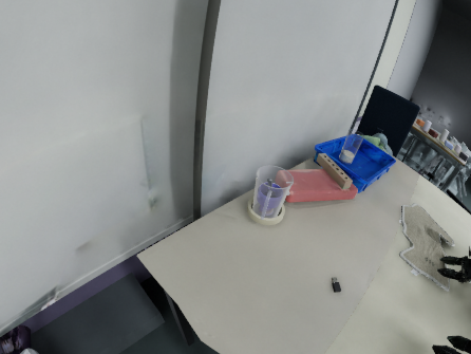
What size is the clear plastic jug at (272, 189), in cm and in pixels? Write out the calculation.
Actual size: about 13.0 cm
Edge pixels: (270, 218), (275, 165)
Size in pixels = sqrt((275 - 270)^2 + (218 - 165)^2) = 53 px
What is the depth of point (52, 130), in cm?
32.7
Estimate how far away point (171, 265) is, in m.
0.453
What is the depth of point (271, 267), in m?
0.496
